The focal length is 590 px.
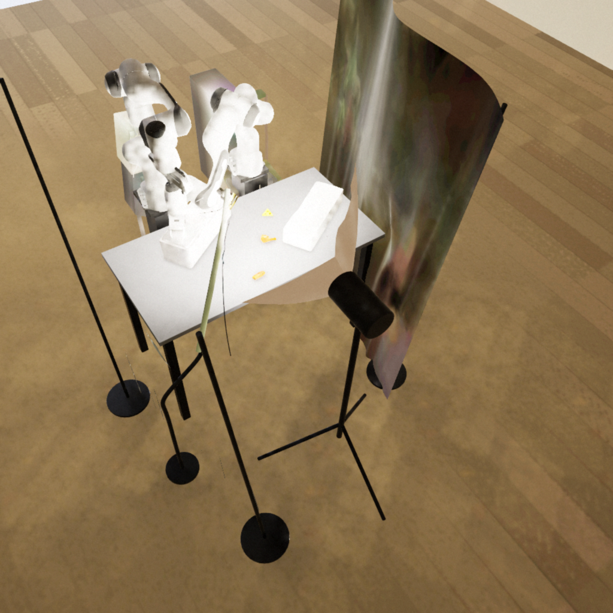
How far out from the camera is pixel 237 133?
286.0cm

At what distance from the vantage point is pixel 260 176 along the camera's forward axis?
307.1 cm

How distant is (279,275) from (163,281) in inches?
20.09

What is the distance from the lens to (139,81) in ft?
7.13

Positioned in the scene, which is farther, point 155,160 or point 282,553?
point 282,553

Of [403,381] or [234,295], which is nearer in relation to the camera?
[234,295]

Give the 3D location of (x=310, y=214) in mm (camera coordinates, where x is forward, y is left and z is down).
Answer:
(2776, -21, -435)

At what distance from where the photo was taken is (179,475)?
2.79m

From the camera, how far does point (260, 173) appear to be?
10.025 ft

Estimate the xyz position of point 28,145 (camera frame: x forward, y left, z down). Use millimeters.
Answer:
(2217, 1050, -609)

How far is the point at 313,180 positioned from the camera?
3064mm

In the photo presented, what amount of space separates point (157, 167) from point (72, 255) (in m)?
0.66

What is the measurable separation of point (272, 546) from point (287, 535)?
80 millimetres

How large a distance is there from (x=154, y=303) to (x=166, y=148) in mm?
726

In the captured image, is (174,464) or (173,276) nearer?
(173,276)

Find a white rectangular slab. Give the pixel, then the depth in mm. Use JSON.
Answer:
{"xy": [304, 230], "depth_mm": 2706}

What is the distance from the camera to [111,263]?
8.664 feet

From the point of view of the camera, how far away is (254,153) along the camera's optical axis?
2.95 meters
